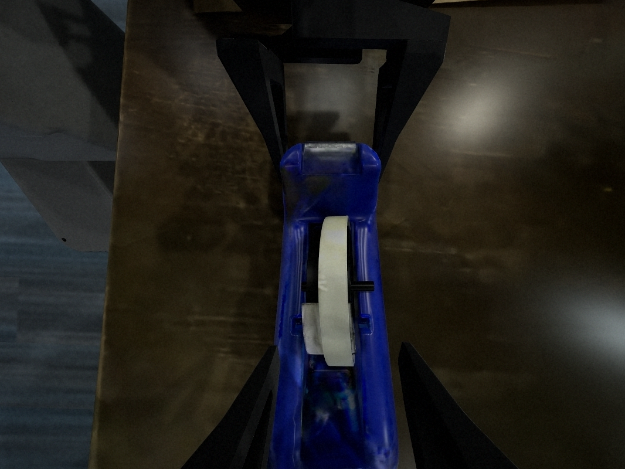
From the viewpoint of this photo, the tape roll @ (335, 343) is 10.8 cm away.
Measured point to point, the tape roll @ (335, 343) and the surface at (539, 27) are 32.6 cm apart.
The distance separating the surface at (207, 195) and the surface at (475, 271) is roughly 25.6 cm.
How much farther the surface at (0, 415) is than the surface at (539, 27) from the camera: 88.6 cm.
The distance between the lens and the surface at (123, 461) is 24.8 cm.
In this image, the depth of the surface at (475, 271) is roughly 21.6 cm.
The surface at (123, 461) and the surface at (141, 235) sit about 20.6 cm from each other.
